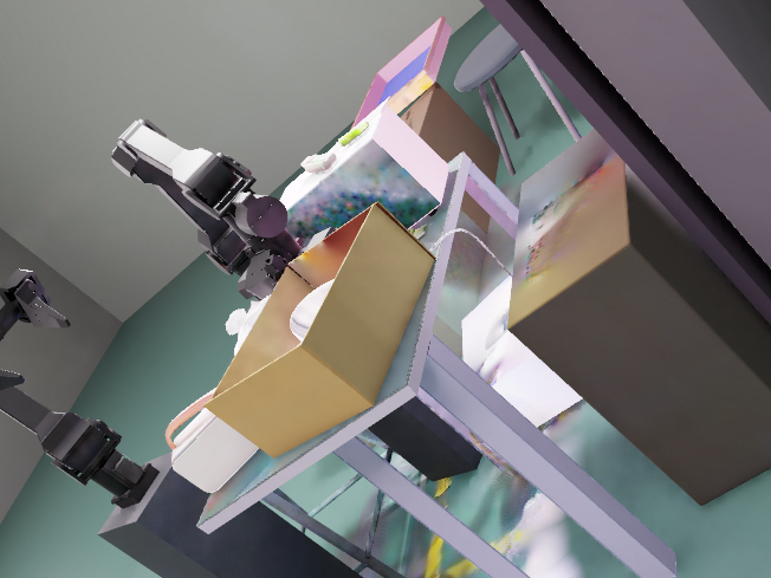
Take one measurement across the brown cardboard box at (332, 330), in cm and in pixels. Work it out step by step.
True span ≈ 34.2 cm
Endpoints: (261, 449), (399, 221)
Span in pixels = √((399 - 261)² + (449 - 221)²) = 267 px
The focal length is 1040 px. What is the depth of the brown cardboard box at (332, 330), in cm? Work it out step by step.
Distance = focal length · true span / span in pixels = 1040 · 34.2 / 267 = 133.2 cm
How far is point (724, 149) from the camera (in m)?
1.407
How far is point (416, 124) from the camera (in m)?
2.941
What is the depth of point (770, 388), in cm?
139.0
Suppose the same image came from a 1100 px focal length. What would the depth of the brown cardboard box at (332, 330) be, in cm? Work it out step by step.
Distance = focal length · true span / span in pixels = 1100 · 34.2 / 267 = 140.9 cm
